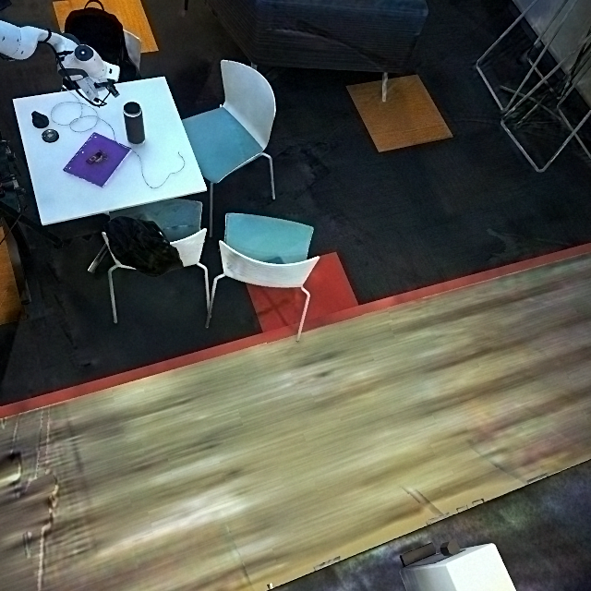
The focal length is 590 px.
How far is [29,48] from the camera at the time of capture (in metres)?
2.168

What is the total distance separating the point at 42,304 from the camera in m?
3.208

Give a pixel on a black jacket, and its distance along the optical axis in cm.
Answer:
(143, 254), 248.3 cm

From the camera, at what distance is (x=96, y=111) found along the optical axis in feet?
9.634

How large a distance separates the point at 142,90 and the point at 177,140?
375 mm

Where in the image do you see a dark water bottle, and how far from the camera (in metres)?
(135,112), 2.775 metres

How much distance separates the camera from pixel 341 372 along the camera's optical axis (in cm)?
330.1

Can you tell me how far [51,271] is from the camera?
3304mm

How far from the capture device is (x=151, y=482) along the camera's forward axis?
9.459ft

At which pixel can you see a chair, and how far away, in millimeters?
(281, 244), 3051 millimeters

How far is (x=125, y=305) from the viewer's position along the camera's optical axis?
3.281 m

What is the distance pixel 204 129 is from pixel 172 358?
1.289 metres

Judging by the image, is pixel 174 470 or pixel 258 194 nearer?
pixel 174 470

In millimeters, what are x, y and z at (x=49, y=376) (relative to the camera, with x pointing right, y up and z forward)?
(-1266, -416, 3038)

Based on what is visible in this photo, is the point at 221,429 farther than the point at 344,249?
No

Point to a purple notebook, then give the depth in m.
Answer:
[95,173], 2.755 m

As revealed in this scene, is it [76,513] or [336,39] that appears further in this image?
[336,39]

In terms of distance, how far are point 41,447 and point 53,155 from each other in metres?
1.405

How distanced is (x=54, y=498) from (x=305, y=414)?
1289 mm

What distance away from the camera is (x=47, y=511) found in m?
2.754

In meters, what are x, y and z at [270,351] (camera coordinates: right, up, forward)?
(-0.142, -0.311, 3.292)
